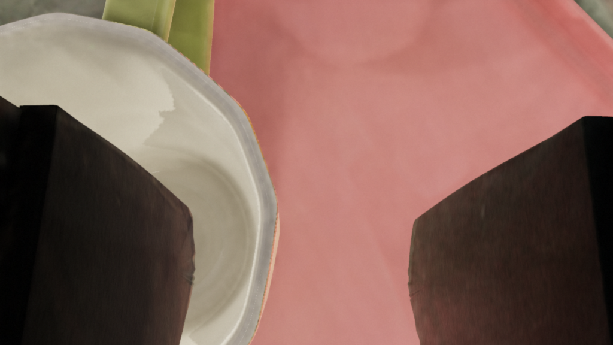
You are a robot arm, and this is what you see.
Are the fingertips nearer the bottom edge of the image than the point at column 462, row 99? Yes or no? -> Yes.
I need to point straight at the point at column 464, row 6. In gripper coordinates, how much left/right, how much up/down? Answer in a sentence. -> To line the gripper up with the point at column 464, row 6 in its own frame, it should move 6.0 cm to the right and 1.9 cm down.
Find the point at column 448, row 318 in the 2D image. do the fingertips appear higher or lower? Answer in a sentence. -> The fingertips are higher in the 2D image.
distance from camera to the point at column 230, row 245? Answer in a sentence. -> Relative to the camera, the point at column 230, row 245 sits at a depth of 22.2 cm.
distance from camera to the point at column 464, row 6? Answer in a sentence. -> Relative to the camera, the point at column 464, row 6 sits at a depth of 24.4 cm.
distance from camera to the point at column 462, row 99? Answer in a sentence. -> Relative to the camera, the point at column 462, row 99 sits at a depth of 24.0 cm.
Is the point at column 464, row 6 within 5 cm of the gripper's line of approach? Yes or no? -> No
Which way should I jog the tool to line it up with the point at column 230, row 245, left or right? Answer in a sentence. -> Compared with the jaws, the point at column 230, row 245 is off to the left.
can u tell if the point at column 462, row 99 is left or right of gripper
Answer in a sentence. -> Relative to the end effector, the point at column 462, row 99 falls on the right.
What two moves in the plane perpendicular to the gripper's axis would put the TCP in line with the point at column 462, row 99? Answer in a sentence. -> To center the point at column 462, row 99 on the tool axis, the gripper moves 5.9 cm to the right and 4.7 cm down.
